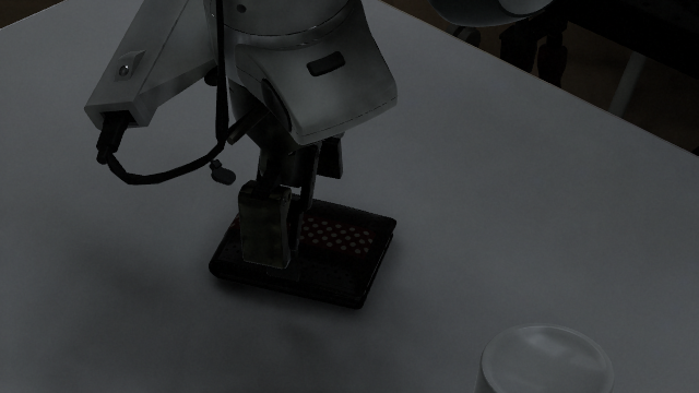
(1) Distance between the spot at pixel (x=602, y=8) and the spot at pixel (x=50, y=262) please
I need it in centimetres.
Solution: 52.7 cm.
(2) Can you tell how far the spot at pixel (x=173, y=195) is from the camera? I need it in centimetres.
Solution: 110.4 cm.
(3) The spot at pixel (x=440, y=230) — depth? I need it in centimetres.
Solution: 108.4 cm.
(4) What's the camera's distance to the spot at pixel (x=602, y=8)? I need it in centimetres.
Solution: 128.6 cm.
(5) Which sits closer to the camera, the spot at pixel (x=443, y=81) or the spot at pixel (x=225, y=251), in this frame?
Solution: The spot at pixel (x=225, y=251).
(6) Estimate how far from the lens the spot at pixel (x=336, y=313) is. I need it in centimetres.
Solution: 100.9 cm.
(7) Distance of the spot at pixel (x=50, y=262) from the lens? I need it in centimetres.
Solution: 103.9 cm.
